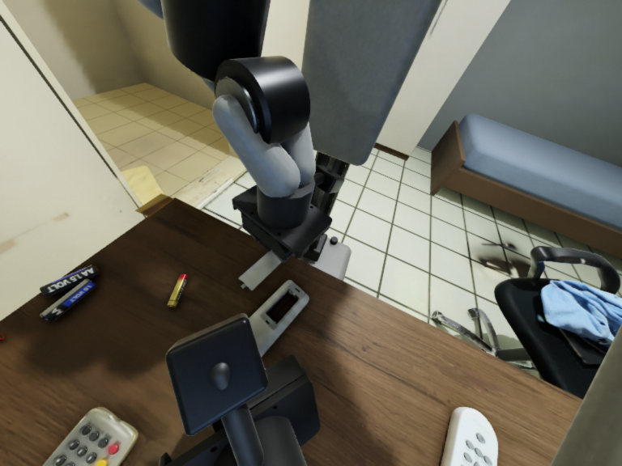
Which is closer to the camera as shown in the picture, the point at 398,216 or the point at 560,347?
the point at 560,347

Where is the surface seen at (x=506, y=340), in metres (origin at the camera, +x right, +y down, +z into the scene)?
(1.123, 0.616, 1.121)

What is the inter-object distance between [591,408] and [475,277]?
1.65 m

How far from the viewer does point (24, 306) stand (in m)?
0.23

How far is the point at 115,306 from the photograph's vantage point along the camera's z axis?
24.8cm

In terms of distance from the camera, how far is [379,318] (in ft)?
1.00

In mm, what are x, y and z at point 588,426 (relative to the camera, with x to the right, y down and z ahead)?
(116, 81, 81)

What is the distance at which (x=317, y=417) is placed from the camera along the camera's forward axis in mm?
164

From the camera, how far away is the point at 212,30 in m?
0.12

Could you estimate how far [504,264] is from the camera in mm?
1486

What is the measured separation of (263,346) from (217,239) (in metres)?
0.19

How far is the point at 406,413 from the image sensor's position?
24.0 centimetres

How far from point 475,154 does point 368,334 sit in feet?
6.26

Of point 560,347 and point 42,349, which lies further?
point 560,347

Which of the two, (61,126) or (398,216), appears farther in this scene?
(398,216)

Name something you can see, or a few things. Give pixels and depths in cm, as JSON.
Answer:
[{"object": "office chair", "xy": [528, 316], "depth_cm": 68.0}, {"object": "dark battery", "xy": [73, 277], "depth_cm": 24.6}, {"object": "light blue cloth", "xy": [595, 307], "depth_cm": 62.1}, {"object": "white remote control", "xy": [266, 332], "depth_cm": 24.5}, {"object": "white flat rectangular block", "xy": [267, 261], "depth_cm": 28.8}]

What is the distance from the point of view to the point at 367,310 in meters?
0.31

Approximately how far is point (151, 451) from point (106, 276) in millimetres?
212
